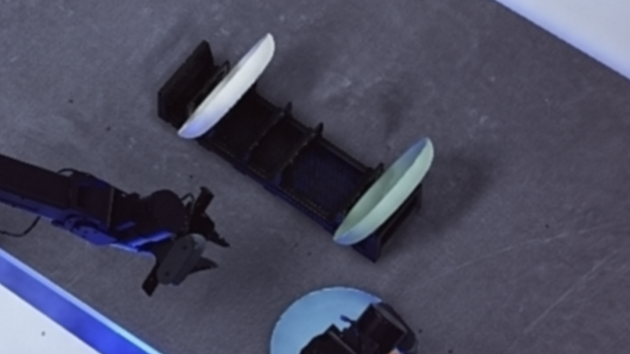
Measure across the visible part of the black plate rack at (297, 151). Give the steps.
Real span: about 11.5 cm
Edges: (265, 189), (308, 126)
Span in pixels = sqrt((308 - 265)^2 + (189 - 126)^2) = 76 px
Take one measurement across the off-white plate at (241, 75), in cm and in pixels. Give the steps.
Real span: about 18.7 cm
Edges: (186, 137), (274, 41)
Span in pixels = sqrt((274 - 186)^2 + (137 - 41)^2) = 130 px
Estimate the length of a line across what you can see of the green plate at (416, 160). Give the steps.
Real span: about 18.9 cm
Edges: (338, 242), (433, 147)
Span in pixels = sqrt((433 - 338)^2 + (242 - 147)^2) = 134 px
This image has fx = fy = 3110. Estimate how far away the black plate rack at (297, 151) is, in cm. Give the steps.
Depth = focal length * real span / span in pixels = 3110 * 11.5 / 76 = 470.6 cm
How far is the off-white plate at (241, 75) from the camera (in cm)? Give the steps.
Depth = focal length * real span / span in pixels = 3110 * 18.7 / 130 = 447.4 cm
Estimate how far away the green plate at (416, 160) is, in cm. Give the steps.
Depth = focal length * real span / span in pixels = 3110 * 18.9 / 134 = 438.6 cm
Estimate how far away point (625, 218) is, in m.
4.521
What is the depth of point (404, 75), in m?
4.643
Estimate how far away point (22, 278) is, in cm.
534.8
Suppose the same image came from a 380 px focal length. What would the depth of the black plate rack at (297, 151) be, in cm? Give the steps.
Depth = focal length * real span / span in pixels = 380 * 11.5 / 76 = 57.5 cm
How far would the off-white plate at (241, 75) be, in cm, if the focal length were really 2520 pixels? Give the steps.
Depth = focal length * real span / span in pixels = 2520 * 18.7 / 130 = 362.5 cm
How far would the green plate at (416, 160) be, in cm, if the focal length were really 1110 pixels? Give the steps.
Depth = focal length * real span / span in pixels = 1110 * 18.9 / 134 = 156.6 cm
